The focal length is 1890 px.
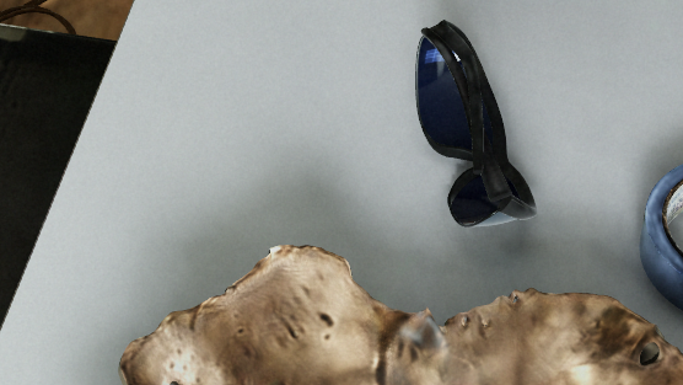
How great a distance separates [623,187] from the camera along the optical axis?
0.983m

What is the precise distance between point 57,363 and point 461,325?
7.74 inches

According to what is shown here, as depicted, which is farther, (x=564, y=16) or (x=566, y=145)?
(x=564, y=16)

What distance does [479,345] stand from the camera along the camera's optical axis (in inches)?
33.88

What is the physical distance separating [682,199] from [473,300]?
4.83 inches

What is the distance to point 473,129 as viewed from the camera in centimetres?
92.0

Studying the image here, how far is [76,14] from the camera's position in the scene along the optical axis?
214.3cm

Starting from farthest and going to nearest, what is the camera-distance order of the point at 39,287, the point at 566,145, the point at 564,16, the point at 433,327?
the point at 564,16
the point at 566,145
the point at 39,287
the point at 433,327

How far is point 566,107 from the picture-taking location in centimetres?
102.2

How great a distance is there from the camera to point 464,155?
98.9cm

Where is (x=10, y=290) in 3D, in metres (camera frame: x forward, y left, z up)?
(1.205, 0.212, -0.063)

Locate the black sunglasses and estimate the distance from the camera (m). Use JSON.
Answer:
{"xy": [442, 103], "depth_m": 1.009}

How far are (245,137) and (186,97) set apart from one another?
0.146 ft

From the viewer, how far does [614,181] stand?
0.986 metres

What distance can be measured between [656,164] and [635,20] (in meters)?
0.112

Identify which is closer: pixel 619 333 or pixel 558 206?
pixel 619 333

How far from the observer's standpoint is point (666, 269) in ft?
3.015

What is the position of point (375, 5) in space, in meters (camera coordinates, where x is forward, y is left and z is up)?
(1.078, -0.019, 0.106)
